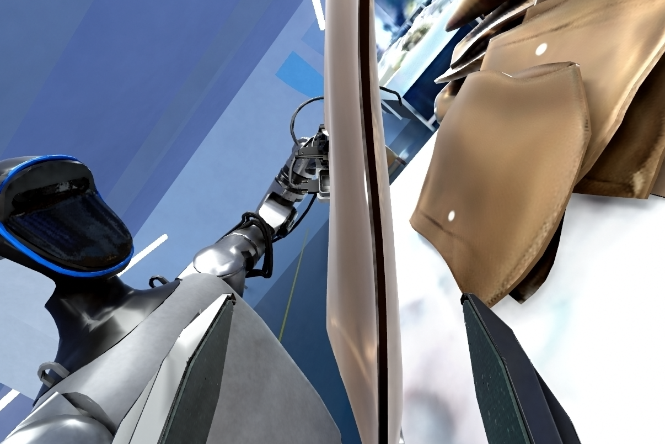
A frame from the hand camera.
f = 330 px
can u tell if the point at 587,153 is left or right of gripper
=> right
How much reach is still needed along the approach axis to get level with the point at 587,153?
=> about 9.0in
